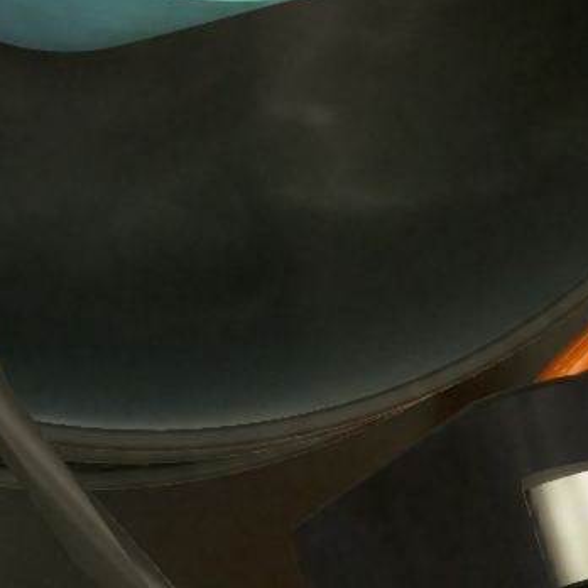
**Is the spot at (53, 480) or the spot at (485, 124) the nearer one?**
The spot at (53, 480).

**How far apart are the spot at (577, 306) and the spot at (583, 196) in real space, point to point?**
2.8 cm.

**Tell me how far into the scene the spot at (105, 387) sits, measured from the camera.**
52.7 cm.

